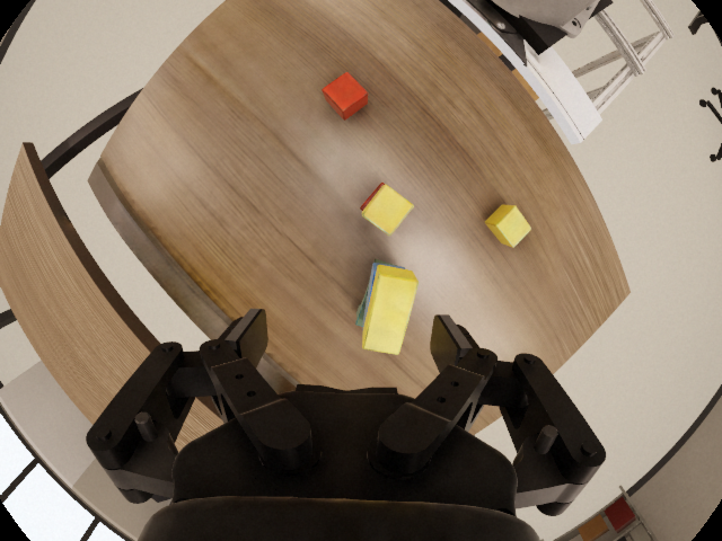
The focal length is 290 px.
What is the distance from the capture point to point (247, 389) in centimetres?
7.1

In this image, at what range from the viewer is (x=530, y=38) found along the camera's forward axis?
8.59 inches

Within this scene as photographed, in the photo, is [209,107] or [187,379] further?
[209,107]

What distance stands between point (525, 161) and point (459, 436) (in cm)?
29.2

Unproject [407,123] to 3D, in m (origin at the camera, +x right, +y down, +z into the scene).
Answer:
(0.045, -0.141, 0.256)

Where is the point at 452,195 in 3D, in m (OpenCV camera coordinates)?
(0.090, -0.074, 0.273)

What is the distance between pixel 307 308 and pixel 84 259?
0.22m

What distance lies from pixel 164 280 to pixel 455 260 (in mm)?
333

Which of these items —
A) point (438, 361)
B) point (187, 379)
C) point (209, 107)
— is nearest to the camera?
point (187, 379)

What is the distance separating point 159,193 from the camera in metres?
0.27

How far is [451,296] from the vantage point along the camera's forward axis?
299 millimetres

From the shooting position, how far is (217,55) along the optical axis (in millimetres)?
234

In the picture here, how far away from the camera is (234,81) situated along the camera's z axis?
24.4cm

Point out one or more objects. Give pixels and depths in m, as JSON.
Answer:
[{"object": "yellow cube", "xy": [376, 212], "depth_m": 0.222}, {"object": "red cube", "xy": [353, 95], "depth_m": 0.223}, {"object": "yellow bar", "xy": [392, 303], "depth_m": 0.208}]

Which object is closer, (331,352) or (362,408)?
(362,408)

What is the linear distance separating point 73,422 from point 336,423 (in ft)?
6.06

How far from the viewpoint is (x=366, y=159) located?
0.27 metres

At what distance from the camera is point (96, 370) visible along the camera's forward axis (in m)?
0.18
